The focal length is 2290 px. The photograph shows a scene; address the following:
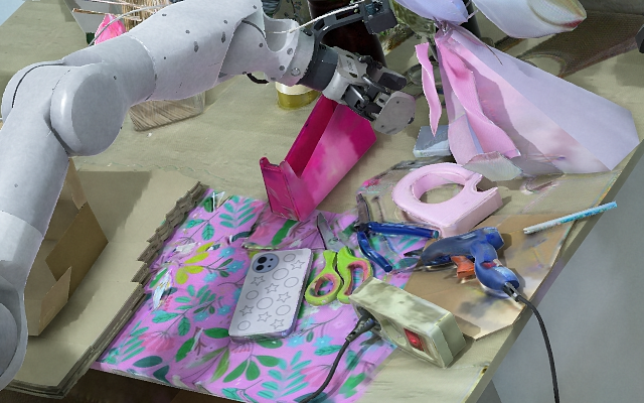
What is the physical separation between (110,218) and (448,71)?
0.537m

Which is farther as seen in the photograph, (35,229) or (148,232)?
(148,232)

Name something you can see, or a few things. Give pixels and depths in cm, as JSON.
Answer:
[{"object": "phone", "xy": [279, 278], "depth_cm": 282.2}, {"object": "cream power strip", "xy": [414, 317], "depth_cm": 260.3}, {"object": "light pink tape cutter", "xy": [468, 215], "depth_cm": 276.8}, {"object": "hot pink tape dispenser", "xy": [334, 155], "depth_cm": 294.2}, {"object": "flat brown cardboard", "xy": [137, 191], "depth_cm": 305.5}, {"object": "pink wrapped bouquet", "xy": [513, 118], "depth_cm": 278.2}]

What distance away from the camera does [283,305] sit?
9.116 feet

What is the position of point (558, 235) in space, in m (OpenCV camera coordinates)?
(0.281, 0.040, 2.708)

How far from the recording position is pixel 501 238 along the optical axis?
2719 mm

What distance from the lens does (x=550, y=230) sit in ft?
8.924

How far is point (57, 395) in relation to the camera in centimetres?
279.7

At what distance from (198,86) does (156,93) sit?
0.083 meters

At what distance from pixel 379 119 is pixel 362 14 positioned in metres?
0.133

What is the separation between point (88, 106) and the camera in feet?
8.319

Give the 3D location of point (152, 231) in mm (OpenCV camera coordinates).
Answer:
(-220, 39, 2973)

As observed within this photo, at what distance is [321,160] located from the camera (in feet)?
9.595

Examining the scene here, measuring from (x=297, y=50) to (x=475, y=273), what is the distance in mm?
365

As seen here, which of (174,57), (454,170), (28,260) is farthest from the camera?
(454,170)

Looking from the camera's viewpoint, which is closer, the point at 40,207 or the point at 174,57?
the point at 40,207

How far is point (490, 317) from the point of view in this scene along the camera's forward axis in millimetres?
2635

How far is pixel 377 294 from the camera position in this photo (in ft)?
8.724
